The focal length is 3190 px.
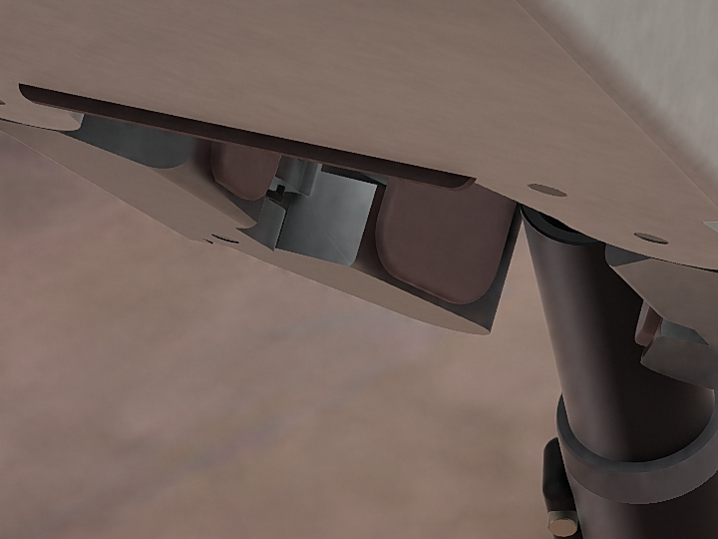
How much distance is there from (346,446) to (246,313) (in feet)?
0.175

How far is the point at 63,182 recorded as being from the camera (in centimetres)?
79.4

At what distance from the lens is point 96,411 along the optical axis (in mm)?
726

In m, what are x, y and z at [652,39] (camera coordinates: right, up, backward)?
(0.032, 0.025, -0.353)

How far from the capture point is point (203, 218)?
0.537 m

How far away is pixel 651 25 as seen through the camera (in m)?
0.351

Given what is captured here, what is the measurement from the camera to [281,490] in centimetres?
70.0

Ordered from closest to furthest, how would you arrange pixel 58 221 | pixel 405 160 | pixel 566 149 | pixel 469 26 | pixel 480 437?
pixel 469 26, pixel 566 149, pixel 405 160, pixel 480 437, pixel 58 221

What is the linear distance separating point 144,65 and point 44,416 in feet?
1.064

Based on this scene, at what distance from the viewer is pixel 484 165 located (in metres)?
0.411

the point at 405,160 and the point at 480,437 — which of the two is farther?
the point at 480,437

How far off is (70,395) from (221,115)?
310mm

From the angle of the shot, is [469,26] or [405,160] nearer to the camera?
[469,26]

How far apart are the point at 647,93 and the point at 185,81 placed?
80 mm

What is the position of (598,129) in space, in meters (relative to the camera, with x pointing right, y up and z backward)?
(0.028, 0.016, -0.370)

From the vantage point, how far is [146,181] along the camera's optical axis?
0.516 metres

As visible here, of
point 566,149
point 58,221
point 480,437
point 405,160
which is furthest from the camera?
point 58,221

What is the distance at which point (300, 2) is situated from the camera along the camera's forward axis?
13.78 inches

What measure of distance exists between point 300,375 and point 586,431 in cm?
13.5

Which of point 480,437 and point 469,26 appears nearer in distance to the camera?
point 469,26

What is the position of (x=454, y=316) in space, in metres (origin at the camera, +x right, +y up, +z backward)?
(0.017, -0.009, -0.576)

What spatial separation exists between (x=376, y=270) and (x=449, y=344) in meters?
0.176

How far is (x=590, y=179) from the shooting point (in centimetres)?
40.0
